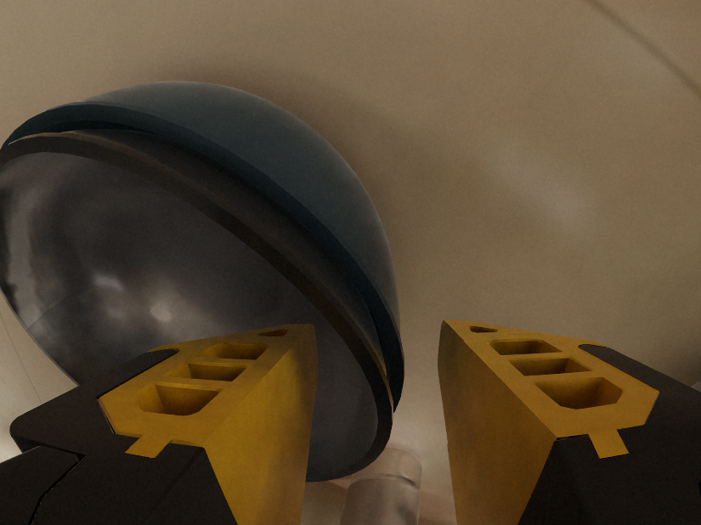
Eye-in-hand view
- distant one of pixel column 27, row 222, pixel column 272, row 471: pixel column 27, row 222
- pixel column 587, row 362 depth (from camera) (cm): 5.9
- shallower of pixel column 503, row 369 and pixel column 7, row 252: pixel column 503, row 369
